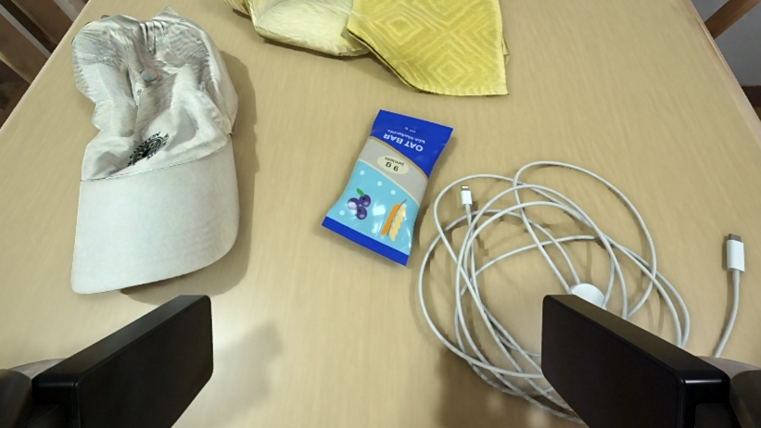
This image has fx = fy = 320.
Q: Tell me the width of the blue snack packet in the real world. Roughly is fine.
A: Somewhere near 6 cm.
Q: distance camera the white cap
Roughly is fine.
A: Approximately 25 cm.
Q: I'd like the distance from the camera to the brown wooden chair located at (50, 13). Roughly is fine.
A: The camera is 52 cm from the brown wooden chair located at (50, 13).
